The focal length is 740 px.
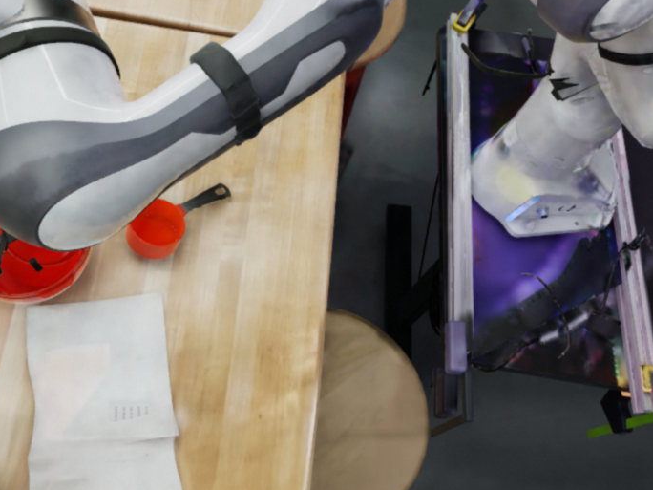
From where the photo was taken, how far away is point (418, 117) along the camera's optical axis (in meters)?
2.11

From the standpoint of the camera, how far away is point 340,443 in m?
1.09

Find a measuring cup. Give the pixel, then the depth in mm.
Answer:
(151, 234), 813 mm

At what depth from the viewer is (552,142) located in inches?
37.16

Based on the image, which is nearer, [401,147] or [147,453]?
[147,453]

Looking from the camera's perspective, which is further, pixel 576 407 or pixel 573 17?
pixel 576 407

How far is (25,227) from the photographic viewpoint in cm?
39.3

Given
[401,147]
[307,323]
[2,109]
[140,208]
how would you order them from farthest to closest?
[401,147] → [307,323] → [140,208] → [2,109]

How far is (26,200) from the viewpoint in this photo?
1.247 ft

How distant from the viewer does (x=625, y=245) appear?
1.10 m

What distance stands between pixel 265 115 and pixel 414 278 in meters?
1.52

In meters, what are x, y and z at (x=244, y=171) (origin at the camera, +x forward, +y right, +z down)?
(0.876, -0.098, -0.088)

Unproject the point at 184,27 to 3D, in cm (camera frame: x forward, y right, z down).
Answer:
(94.1, -18.3, -28.1)

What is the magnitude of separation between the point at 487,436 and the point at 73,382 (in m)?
1.29

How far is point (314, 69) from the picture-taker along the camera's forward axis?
427 millimetres

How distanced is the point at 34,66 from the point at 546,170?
2.452 feet

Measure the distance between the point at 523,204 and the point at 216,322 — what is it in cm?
48.5

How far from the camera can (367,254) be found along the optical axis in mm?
1925
